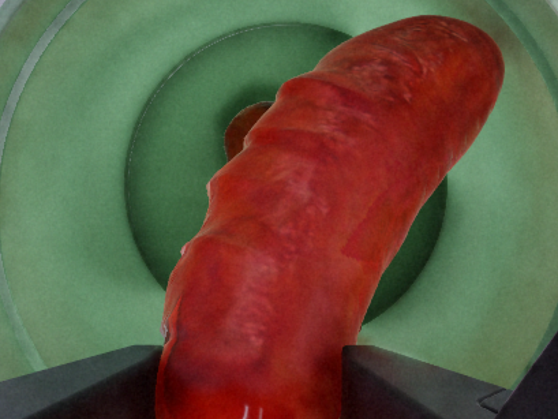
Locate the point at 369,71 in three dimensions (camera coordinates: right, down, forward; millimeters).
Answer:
(14, -21, 137)

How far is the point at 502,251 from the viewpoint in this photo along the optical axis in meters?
0.20

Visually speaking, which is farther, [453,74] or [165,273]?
[165,273]

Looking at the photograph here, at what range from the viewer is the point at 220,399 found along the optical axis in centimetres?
9.8

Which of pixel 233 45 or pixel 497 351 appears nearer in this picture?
pixel 497 351

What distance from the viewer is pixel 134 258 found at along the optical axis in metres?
0.27

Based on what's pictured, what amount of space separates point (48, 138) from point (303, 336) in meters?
0.09

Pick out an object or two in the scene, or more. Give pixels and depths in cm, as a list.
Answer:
- large red sausage [379,105]: 13.1 cm

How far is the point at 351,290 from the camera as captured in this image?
116 millimetres

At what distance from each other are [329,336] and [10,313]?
0.07m

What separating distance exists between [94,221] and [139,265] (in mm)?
44

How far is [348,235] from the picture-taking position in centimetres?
11.9

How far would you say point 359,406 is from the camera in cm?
9.3

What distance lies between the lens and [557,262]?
0.15 m

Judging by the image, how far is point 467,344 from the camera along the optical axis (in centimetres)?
18.8

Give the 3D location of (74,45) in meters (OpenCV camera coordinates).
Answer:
(-0.037, -0.029, 0.161)

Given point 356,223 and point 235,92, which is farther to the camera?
point 235,92

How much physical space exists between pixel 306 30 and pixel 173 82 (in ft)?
0.14
